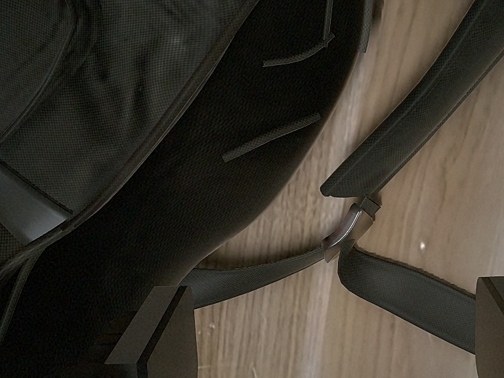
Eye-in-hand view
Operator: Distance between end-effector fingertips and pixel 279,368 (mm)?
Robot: Roughly 288 millimeters.
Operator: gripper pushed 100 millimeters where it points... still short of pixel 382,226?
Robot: yes
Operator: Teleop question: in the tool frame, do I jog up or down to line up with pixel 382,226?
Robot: You'd move down.
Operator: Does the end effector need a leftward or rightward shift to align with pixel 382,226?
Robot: The answer is right.
